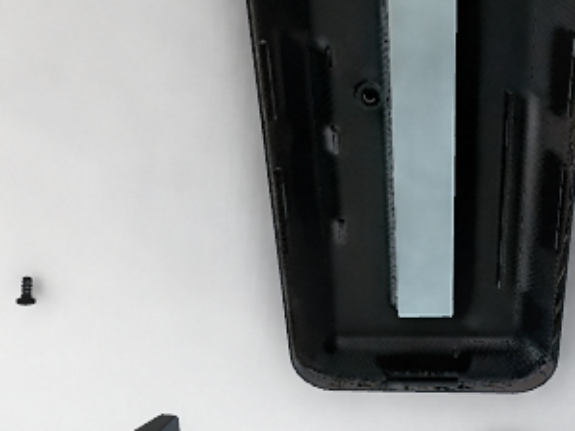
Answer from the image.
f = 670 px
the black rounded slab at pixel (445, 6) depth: 0.115 meters
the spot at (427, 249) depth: 0.135 meters
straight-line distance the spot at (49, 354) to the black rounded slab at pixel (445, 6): 0.125 meters
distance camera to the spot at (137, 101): 0.141 meters
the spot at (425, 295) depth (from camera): 0.140 meters
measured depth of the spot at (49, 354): 0.174 meters
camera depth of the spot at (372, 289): 0.146 meters
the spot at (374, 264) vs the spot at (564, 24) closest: the spot at (564, 24)
